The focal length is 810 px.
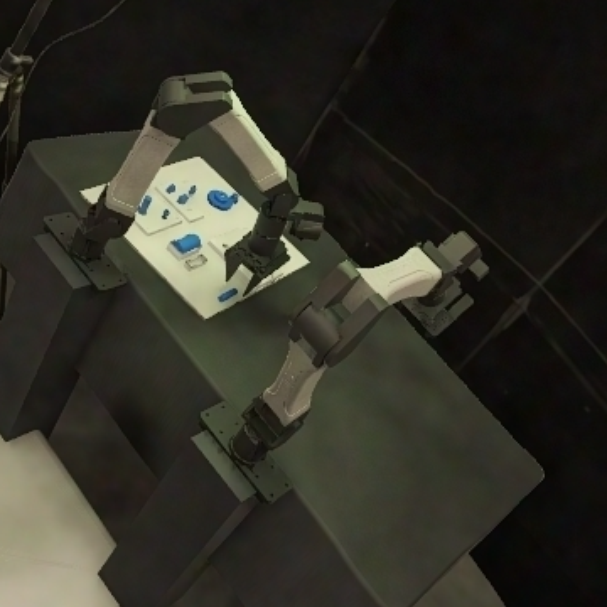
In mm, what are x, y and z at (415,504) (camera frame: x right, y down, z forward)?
(213, 382, 1531)

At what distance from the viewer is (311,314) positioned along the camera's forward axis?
112.9 centimetres

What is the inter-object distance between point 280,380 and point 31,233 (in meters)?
0.784

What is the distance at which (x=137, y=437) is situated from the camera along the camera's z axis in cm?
166.1

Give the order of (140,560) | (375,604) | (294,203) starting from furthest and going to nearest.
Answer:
(140,560)
(294,203)
(375,604)

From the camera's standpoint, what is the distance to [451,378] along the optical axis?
184.9 cm

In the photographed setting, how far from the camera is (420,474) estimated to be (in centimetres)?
159.3

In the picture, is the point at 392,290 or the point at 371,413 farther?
the point at 371,413

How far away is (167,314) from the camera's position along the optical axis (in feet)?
5.117

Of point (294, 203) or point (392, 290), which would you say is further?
point (294, 203)

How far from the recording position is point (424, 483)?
1.582 metres

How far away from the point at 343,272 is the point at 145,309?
0.575m

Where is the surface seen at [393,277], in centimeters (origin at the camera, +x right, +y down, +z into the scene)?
(13.1, -3.8, 117.1)

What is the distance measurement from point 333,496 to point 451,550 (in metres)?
0.249

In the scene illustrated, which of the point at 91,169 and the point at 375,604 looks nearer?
the point at 375,604

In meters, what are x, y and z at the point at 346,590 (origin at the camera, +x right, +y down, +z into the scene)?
(0.074, 0.491, 1.381)

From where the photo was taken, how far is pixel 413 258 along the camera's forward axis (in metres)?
1.238

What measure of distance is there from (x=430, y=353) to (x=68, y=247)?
851 mm

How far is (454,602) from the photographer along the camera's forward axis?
2401 millimetres

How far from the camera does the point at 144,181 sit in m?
1.419

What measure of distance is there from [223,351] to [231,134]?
0.430 meters

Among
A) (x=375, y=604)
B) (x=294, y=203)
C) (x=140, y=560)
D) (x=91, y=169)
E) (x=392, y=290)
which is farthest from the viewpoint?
(x=91, y=169)

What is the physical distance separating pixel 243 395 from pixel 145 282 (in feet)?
0.993
